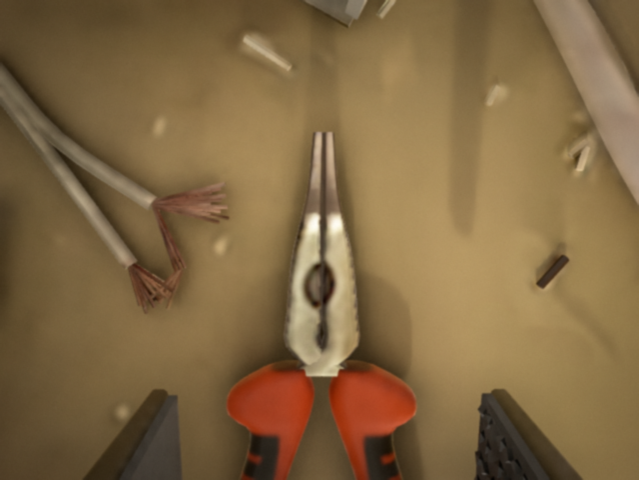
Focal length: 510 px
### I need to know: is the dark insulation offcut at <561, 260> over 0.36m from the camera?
no

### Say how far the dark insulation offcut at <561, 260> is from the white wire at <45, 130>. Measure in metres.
0.15m

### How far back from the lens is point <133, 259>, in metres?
0.15m

